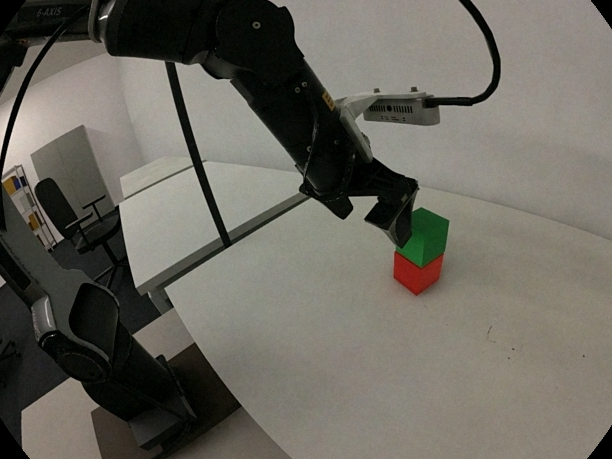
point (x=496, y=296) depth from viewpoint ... 27 cm
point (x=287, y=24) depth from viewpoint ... 13 cm
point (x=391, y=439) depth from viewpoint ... 17 cm
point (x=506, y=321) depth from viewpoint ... 23 cm
